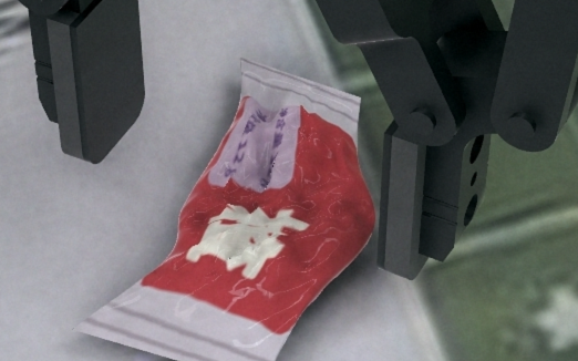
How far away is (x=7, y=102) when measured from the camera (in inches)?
17.47

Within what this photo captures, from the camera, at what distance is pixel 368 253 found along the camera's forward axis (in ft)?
1.355

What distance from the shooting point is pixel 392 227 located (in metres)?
0.373

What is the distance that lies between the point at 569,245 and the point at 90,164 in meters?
0.103

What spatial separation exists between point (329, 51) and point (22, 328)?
0.303 feet

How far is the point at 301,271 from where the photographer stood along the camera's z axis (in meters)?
0.398

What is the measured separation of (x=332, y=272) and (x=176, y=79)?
0.068m

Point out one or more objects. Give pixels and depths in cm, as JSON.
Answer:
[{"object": "red packaged snack", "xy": [205, 295], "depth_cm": 39.6}]

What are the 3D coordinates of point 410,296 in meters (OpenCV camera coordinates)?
(0.024, 0.023, 0.406)

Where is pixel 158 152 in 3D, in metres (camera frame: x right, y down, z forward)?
(-0.028, -0.006, 0.432)

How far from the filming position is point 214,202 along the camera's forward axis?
40.8cm

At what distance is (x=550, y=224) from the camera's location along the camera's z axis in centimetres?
41.3

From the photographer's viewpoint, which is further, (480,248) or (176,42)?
(176,42)

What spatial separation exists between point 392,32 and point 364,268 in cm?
8.8

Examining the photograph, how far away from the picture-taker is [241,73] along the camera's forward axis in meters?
0.432

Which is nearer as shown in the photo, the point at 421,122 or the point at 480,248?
the point at 421,122

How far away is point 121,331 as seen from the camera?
398mm

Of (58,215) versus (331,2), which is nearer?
(331,2)
